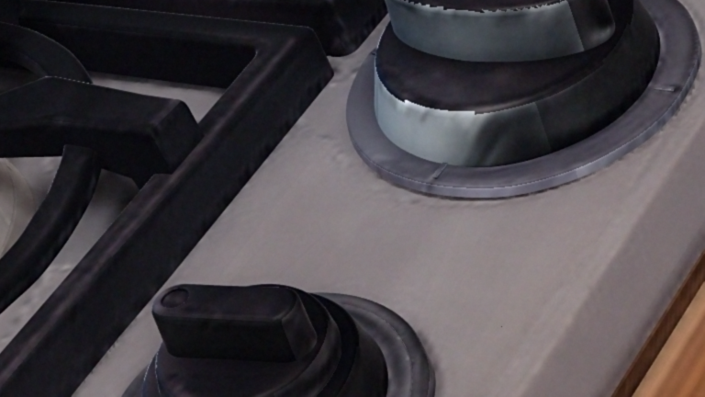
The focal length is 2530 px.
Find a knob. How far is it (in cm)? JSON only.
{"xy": [578, 28], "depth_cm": 39.4}
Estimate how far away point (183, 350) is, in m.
0.36
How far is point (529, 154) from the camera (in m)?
0.39
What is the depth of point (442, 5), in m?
0.40
